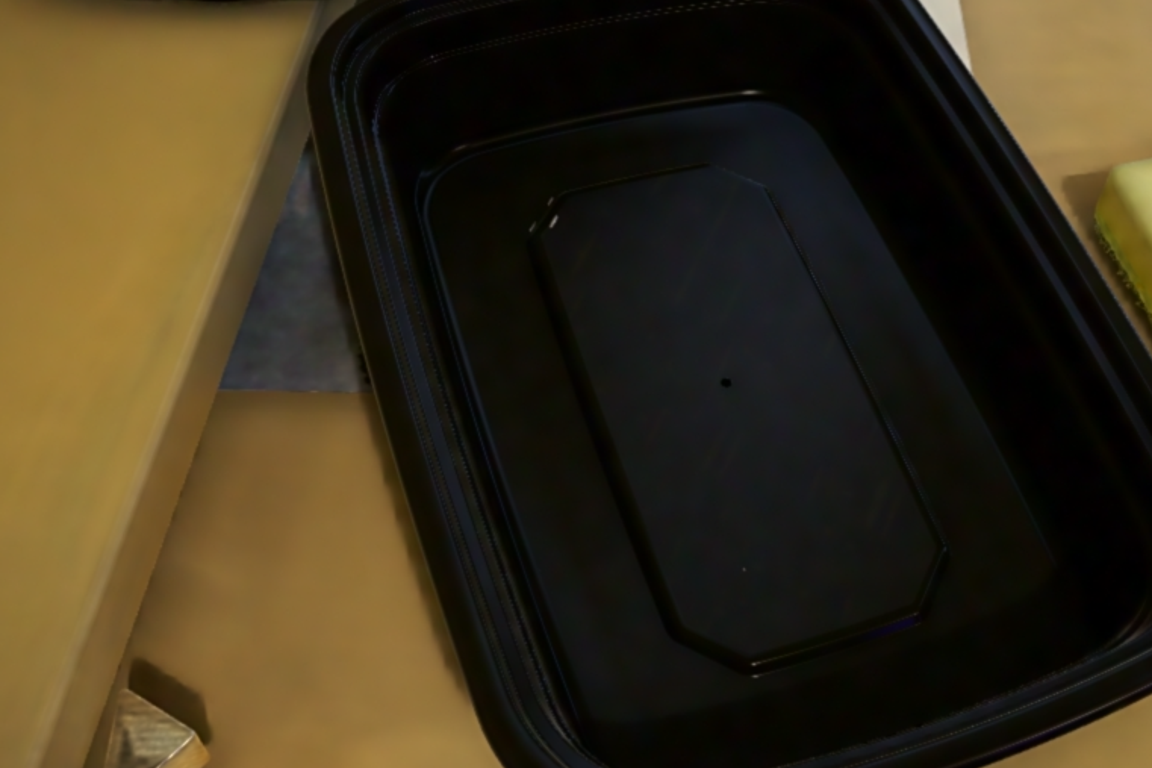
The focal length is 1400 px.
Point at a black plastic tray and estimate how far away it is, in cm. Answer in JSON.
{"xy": [753, 224], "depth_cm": 35.6}
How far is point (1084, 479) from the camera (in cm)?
30.2
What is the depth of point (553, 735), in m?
0.239
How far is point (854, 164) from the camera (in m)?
0.372
